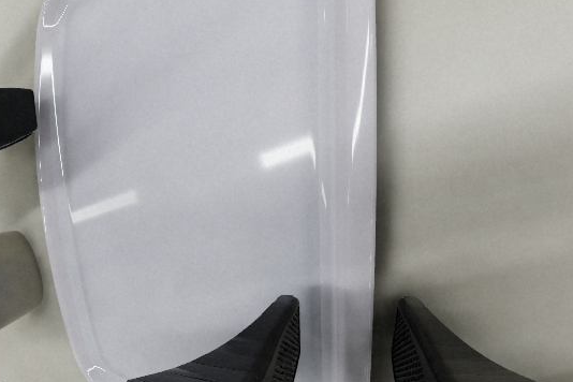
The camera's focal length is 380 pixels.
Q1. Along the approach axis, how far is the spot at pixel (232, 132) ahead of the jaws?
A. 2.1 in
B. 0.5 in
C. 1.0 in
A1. C

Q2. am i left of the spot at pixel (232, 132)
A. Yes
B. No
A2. B

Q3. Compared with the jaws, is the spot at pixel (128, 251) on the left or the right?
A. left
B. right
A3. A

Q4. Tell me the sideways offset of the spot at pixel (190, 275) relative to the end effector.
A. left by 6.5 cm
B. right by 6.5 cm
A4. A

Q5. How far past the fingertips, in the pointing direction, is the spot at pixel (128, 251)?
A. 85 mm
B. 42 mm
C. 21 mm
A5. B

